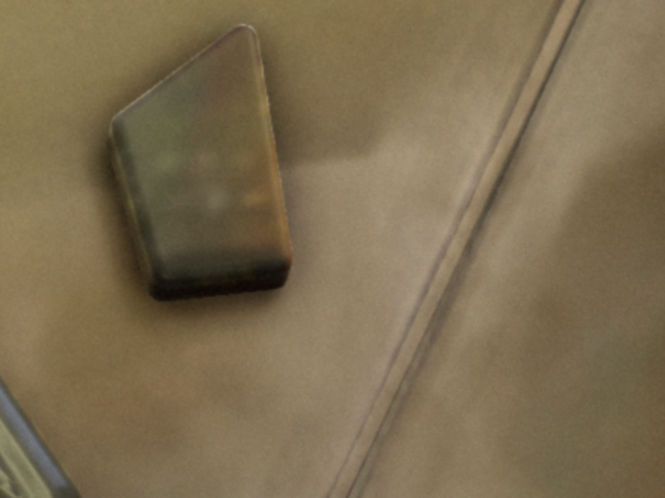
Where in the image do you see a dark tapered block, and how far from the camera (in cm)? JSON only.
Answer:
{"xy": [217, 149], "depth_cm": 161.0}

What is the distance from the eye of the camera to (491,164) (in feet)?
5.410

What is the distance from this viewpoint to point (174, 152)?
1607 mm

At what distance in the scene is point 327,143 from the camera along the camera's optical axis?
1.635 meters

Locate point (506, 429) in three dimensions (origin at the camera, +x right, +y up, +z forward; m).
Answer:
(0.056, -0.058, 1.596)

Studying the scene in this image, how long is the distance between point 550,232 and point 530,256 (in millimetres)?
11

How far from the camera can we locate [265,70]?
164.4 centimetres

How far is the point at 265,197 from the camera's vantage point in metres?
1.605

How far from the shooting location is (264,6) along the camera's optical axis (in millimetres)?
1655

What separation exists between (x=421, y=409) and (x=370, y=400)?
1.7 cm

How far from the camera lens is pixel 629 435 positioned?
5.258ft

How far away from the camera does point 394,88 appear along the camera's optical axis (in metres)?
1.649

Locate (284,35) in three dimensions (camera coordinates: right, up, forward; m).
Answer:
(-0.016, 0.071, 1.651)
